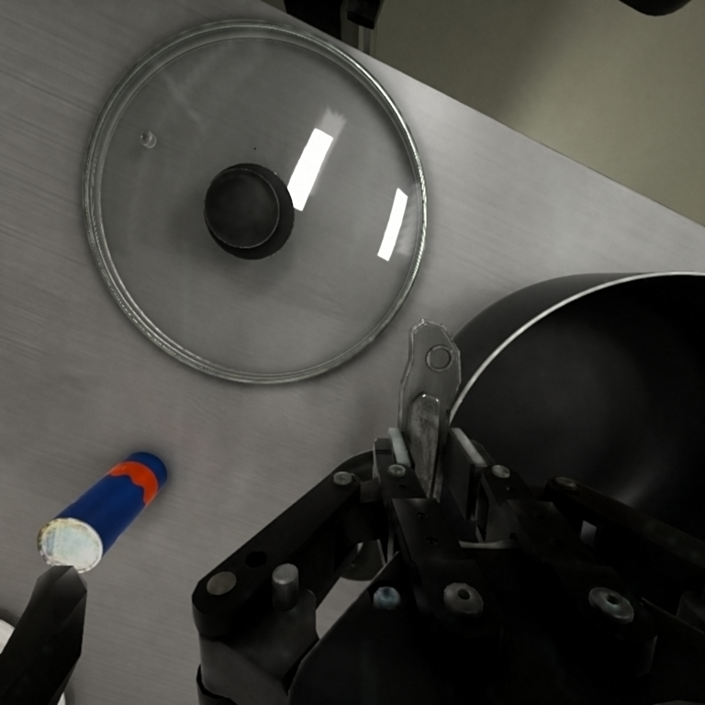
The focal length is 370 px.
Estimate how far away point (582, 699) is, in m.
0.056
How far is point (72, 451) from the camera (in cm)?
31.2
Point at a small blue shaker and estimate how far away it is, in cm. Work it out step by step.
Pixel: (102, 523)
Edge pixels: (86, 490), (122, 534)
Apparent span = sqrt((122 - 86)^2 + (534 - 490)^2) = 57 px
Real span ≈ 4.0 cm
Distance from the camera = focal length * real span / apparent span = 370 * 4.0 / 57 = 26.0 cm
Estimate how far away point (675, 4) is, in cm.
20.2
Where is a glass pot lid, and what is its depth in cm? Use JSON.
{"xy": [257, 222], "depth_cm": 22.0}
